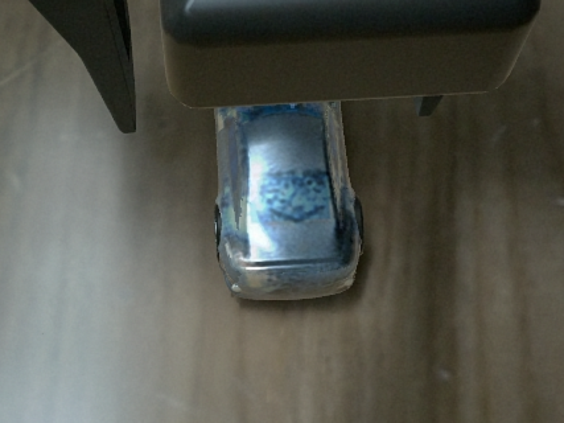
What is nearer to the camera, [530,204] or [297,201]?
[297,201]

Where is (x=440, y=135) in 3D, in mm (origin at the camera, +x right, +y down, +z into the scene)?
(38, -18, 311)

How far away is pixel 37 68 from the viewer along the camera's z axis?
12.44 inches

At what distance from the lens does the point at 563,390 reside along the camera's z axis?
28.3 centimetres

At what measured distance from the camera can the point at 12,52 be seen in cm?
31.8

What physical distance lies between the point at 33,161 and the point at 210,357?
6.5 centimetres

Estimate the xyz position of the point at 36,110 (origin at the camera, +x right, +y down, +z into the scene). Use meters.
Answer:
(-0.059, -0.024, 0.311)

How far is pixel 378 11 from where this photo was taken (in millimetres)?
137

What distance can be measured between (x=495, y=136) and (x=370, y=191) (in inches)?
1.35

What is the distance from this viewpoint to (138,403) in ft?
0.914

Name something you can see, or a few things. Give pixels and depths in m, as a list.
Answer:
- blue grey toy car [280,233]: 0.278 m

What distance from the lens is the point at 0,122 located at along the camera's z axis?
30.9 cm

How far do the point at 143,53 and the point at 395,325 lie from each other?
0.093 m

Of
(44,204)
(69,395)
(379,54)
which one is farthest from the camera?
(44,204)

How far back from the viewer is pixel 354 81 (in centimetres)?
14.9

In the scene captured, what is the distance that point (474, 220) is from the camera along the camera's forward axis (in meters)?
0.301

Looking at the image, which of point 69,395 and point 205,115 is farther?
point 205,115

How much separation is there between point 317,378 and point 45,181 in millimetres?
80
